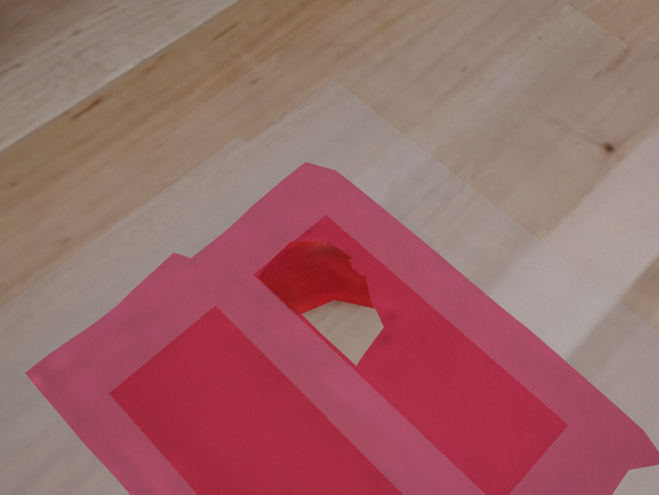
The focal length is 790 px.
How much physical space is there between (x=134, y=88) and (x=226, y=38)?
4.6 centimetres

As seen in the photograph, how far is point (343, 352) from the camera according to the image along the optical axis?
26.4 centimetres

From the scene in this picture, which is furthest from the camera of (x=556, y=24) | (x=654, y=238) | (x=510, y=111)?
(x=556, y=24)

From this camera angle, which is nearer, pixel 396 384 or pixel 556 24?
pixel 396 384

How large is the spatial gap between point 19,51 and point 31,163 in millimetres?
58

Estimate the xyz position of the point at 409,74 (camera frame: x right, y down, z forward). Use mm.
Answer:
(33, -72, 329)

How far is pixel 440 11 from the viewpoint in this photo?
1.146 ft

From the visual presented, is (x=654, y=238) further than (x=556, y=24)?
No

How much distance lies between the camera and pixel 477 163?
12.10 inches

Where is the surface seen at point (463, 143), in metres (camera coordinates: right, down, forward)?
(0.053, -0.041, 0.312)

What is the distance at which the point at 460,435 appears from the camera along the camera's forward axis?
0.825 ft

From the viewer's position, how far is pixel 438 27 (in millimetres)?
344

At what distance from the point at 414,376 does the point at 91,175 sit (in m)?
0.14

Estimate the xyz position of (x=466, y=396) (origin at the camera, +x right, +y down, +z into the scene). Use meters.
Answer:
(0.044, 0.048, 0.258)

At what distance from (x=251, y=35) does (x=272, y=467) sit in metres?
0.18

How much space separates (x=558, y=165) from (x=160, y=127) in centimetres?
15.6

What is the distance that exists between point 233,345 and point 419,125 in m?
0.12

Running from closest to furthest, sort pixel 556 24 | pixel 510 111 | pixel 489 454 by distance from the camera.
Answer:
pixel 489 454 < pixel 510 111 < pixel 556 24

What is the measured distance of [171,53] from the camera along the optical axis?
0.33m

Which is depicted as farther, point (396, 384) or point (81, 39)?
point (81, 39)

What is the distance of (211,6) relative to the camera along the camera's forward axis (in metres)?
0.34

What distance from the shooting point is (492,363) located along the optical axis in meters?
0.26

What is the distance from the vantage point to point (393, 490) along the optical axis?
9.51 inches
